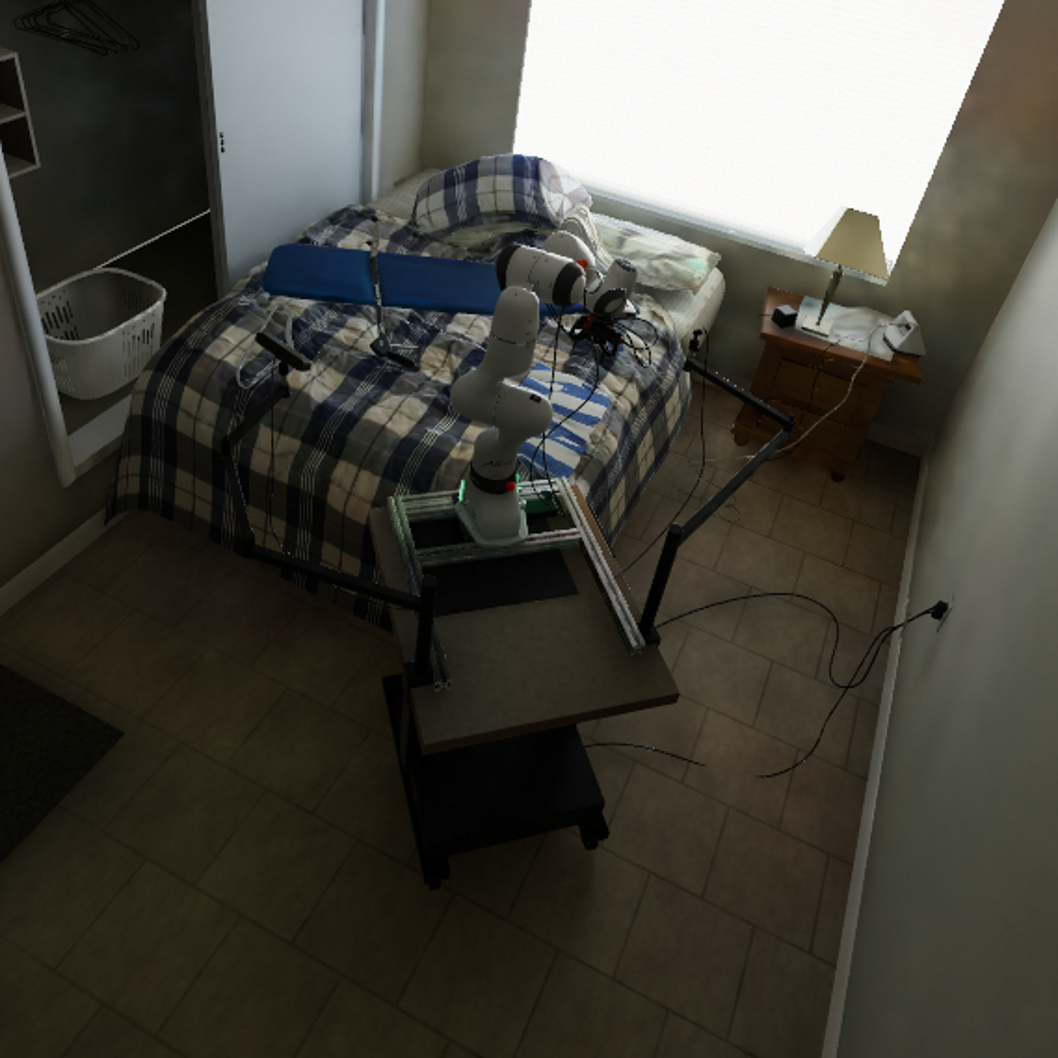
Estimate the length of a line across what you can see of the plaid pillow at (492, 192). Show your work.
Actual span ~ 69.4 cm
Edge pixels: (416, 197), (583, 188)
Span in pixels = sqrt((583 - 416)**2 + (197 - 188)**2) = 167 px
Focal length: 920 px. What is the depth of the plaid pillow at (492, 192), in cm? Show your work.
Distance from the camera = focal length * actual span / span in pixels = 920 * 69.4 / 167 = 382.3 cm
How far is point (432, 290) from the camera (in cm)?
338.8
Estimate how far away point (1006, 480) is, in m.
2.60
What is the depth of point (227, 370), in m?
2.88
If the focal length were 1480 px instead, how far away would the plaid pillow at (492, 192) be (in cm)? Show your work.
Distance from the camera = focal length * actual span / span in pixels = 1480 * 69.4 / 167 = 615.0 cm
